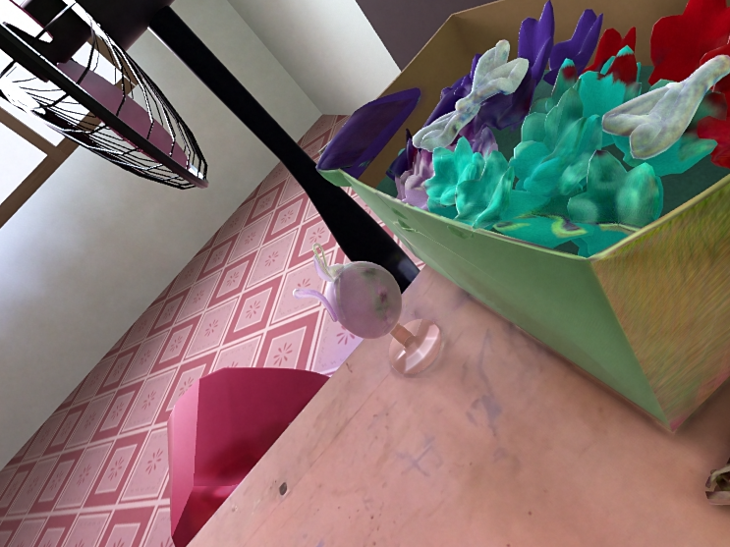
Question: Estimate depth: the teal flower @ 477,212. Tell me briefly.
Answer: Maybe 0.174 m.

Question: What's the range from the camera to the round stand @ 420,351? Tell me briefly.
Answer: It's about 0.325 m away.

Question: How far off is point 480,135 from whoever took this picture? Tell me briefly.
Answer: Estimated at 0.247 m.

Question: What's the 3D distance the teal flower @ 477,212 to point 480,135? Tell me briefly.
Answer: Just about 0.096 m.

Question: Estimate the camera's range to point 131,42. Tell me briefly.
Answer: Close to 0.408 m.

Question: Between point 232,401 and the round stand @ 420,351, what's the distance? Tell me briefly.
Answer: Approximately 0.498 m.

